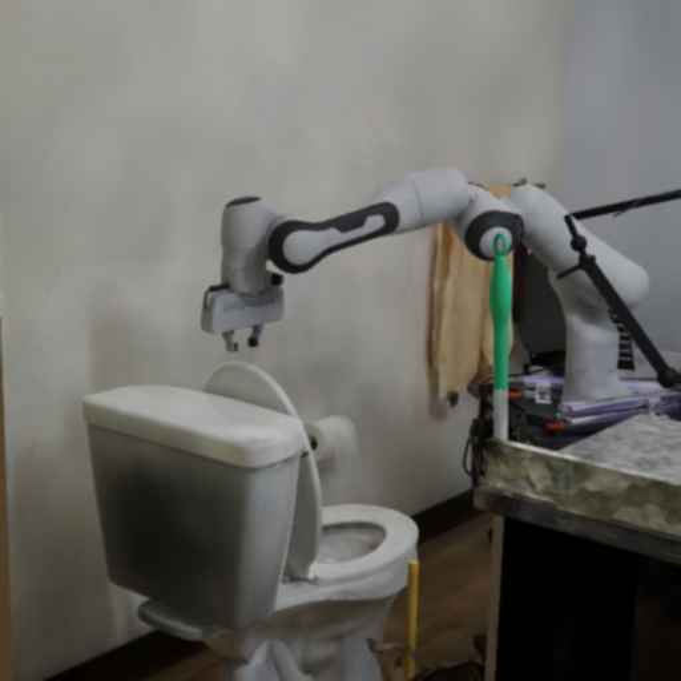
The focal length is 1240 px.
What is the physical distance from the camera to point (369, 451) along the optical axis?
3.638m

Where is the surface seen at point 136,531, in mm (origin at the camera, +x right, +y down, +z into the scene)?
(-400, 374, 2422)

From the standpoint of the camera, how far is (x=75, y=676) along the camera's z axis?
2854 millimetres

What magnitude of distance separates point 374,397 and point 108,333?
1062mm

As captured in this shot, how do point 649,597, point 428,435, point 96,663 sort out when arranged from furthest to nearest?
point 428,435 > point 96,663 > point 649,597

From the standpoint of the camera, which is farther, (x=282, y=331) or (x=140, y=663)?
(x=282, y=331)

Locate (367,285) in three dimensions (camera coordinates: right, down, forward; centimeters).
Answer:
(7.7, -15.6, 350.5)

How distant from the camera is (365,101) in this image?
11.040 feet

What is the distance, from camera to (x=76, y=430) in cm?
274.5

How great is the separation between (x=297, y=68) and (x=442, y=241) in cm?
79.1

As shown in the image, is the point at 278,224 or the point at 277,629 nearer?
the point at 278,224

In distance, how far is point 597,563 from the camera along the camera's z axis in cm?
211.5

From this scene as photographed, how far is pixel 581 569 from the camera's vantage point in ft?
6.789

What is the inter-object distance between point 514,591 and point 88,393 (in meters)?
1.225

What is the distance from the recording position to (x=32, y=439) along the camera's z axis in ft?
8.703

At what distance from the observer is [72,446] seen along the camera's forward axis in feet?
9.000

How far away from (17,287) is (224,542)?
0.722 metres

